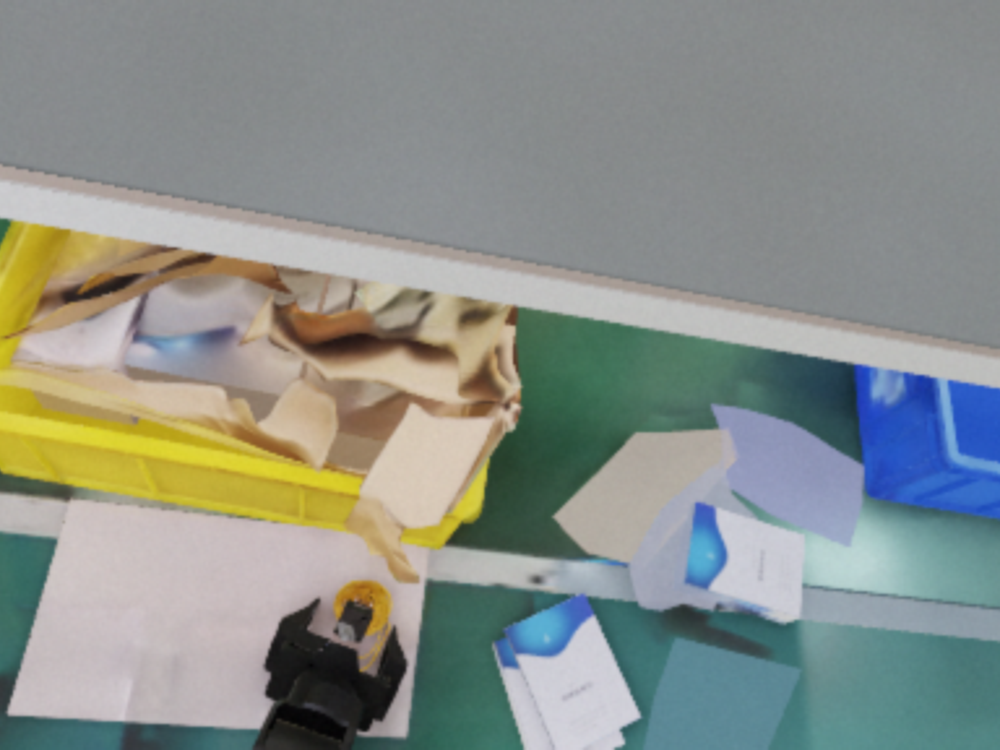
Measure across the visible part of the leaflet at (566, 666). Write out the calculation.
True span ≈ 13.9 cm
Edges: (542, 612), (600, 739)
Span in pixels = √((600 - 542)² + (739 - 612)²) = 140 px
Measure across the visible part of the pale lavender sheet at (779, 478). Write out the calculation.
True span ≈ 11.6 cm
Edges: (765, 511), (801, 427)
Span in pixels = √((801 - 765)² + (511 - 427)²) = 91 px
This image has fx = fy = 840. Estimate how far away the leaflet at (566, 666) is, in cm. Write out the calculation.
Depth = focal length × true span / span in pixels = 840 × 13.9 / 140 = 83.4 cm
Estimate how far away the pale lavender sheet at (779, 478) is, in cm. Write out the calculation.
Depth = focal length × true span / span in pixels = 840 × 11.6 / 91 = 107.1 cm
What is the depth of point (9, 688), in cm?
76.2
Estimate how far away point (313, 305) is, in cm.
84.1
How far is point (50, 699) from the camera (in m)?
0.765
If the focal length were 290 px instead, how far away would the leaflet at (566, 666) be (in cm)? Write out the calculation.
Depth = focal length × true span / span in pixels = 290 × 13.9 / 140 = 28.8 cm
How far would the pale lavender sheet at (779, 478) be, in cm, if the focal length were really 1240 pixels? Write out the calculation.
Depth = focal length × true span / span in pixels = 1240 × 11.6 / 91 = 158.1 cm
